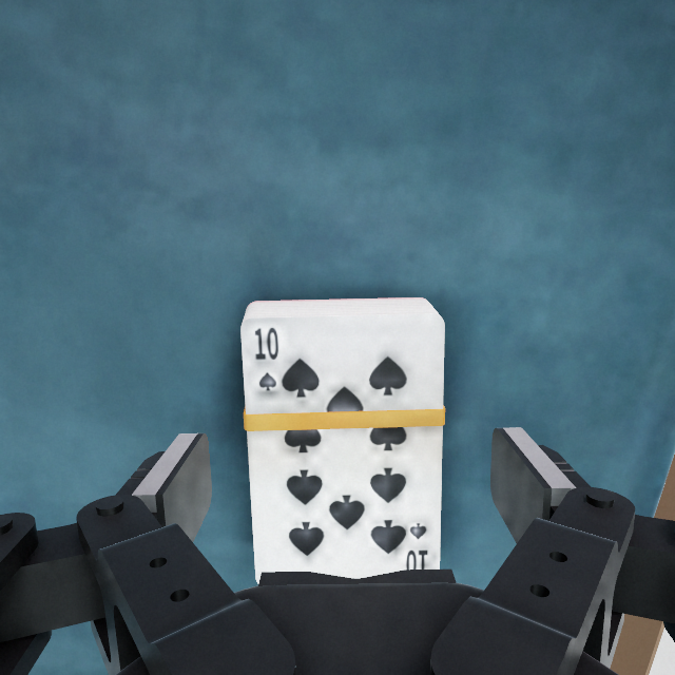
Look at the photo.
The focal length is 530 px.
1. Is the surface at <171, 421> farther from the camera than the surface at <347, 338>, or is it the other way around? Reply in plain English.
The surface at <171, 421> is deeper.
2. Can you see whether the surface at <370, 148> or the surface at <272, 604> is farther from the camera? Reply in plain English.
The surface at <370, 148> sits farther back.
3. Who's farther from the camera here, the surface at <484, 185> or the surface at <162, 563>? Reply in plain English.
The surface at <484, 185> is the more distant one.
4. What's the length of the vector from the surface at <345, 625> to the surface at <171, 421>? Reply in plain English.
Roughly 4.5 inches.
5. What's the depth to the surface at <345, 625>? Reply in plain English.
Depth: 2.9 inches.
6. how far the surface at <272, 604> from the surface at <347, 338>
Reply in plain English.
Around 3.3 inches.
